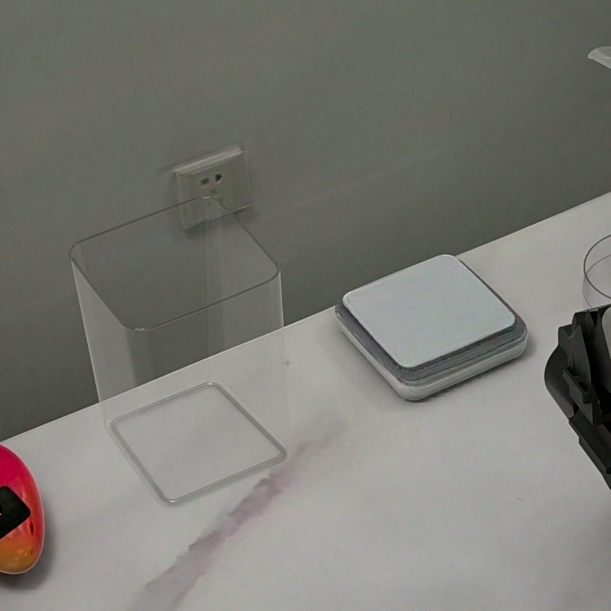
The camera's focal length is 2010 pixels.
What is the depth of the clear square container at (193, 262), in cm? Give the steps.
Physical size ≈ 20.4 cm
Edges: (163, 208), (221, 489)
Apparent size = √((221 - 163)² + (489 - 208)²) = 287 px
Distance = focal length × physical size / apparent size = 2010 × 20.4 / 287 = 142.9 cm
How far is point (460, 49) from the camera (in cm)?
248.2
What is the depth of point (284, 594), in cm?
136.3
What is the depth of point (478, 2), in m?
2.454
